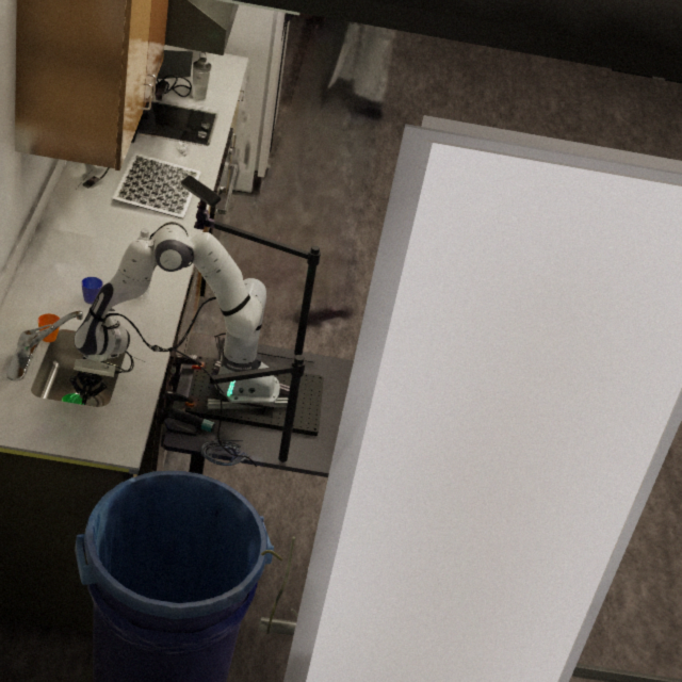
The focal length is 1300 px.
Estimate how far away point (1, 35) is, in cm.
410.1
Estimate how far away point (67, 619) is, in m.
4.64
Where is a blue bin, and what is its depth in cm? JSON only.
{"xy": [160, 588], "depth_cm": 441.1}
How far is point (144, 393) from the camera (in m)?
4.42
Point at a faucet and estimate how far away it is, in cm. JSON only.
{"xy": [12, 373], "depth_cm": 437.1}
